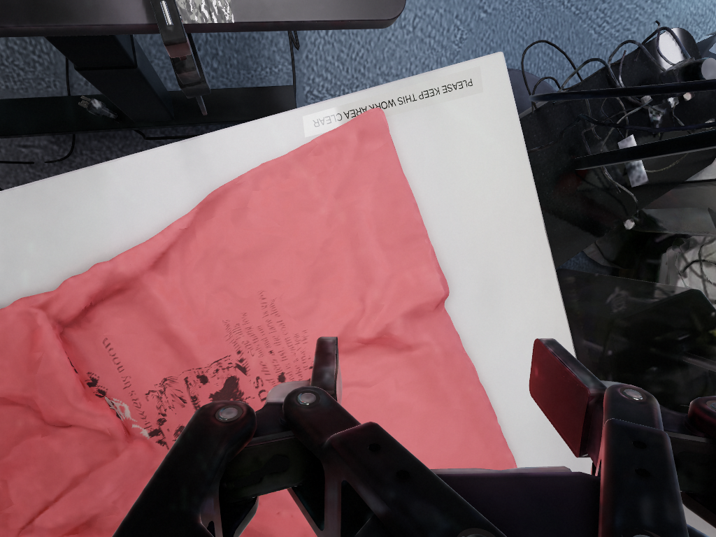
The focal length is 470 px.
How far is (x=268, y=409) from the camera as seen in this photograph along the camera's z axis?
121mm

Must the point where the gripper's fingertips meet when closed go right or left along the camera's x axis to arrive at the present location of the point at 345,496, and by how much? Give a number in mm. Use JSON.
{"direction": "left", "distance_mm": 29}

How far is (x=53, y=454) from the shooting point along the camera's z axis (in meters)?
0.398

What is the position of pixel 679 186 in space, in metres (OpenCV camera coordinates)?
(0.664, -0.170, 0.981)

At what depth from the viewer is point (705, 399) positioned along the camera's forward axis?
11.8 cm

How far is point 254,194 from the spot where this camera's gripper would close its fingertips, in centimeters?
28.8

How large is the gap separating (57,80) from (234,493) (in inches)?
46.80

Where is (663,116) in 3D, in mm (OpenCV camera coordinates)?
(569, -283, 882)

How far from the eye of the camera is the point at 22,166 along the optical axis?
40.20 inches

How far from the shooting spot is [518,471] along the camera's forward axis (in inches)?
3.82

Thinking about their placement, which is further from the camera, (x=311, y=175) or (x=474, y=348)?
(x=474, y=348)

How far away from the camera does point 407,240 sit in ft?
1.483

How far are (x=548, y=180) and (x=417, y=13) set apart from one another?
60.0 cm

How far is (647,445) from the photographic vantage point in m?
0.093

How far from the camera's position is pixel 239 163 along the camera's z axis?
1.364 ft

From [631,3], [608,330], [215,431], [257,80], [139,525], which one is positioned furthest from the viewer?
[631,3]

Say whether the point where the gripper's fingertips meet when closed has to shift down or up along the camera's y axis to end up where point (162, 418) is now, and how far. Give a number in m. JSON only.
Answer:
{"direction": "down", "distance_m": 0.101}

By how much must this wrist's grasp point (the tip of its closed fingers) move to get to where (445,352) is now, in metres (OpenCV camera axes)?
(0.061, 0.052, 0.300)

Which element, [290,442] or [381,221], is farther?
[381,221]

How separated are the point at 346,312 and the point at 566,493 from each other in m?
0.360

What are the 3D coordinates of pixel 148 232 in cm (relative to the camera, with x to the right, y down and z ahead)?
(-17.9, -3.1, 40.6)

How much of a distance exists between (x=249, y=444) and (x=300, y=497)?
0.020m

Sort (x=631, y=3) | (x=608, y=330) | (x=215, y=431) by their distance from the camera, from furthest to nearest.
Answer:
(x=631, y=3) > (x=608, y=330) > (x=215, y=431)

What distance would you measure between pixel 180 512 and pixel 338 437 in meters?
0.031

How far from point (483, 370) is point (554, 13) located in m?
1.153

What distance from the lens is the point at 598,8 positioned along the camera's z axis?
1.274m

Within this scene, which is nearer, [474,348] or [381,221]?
[381,221]
